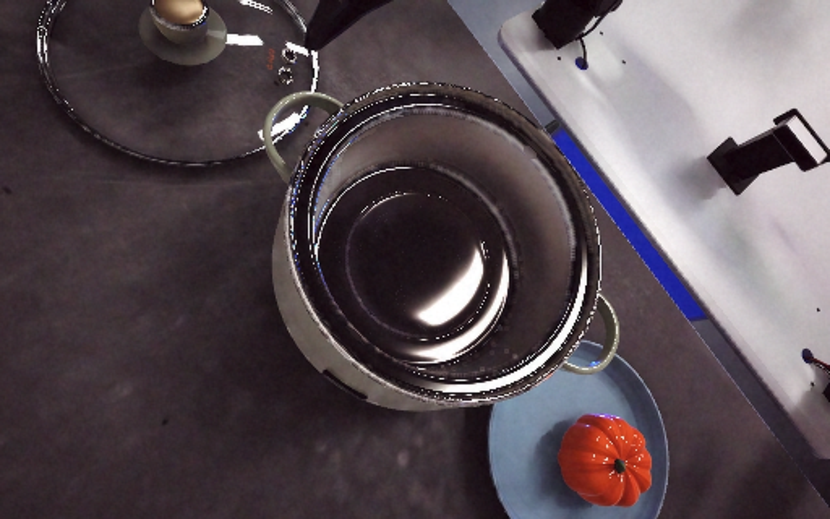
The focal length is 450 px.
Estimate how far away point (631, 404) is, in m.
0.468
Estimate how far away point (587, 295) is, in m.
0.340
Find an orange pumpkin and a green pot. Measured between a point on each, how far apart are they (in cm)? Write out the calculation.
Orange pumpkin: at (603, 461), depth ≈ 38.6 cm
Green pot: at (496, 286), depth ≈ 41.4 cm
Gap across the image ≈ 17.2 cm
Depth gap = 41.4 − 38.6 = 2.8 cm
Distance = √(gap across the image² + depth gap²) = √(17.2² + 2.8²) = 17.4 cm
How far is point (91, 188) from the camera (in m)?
0.376
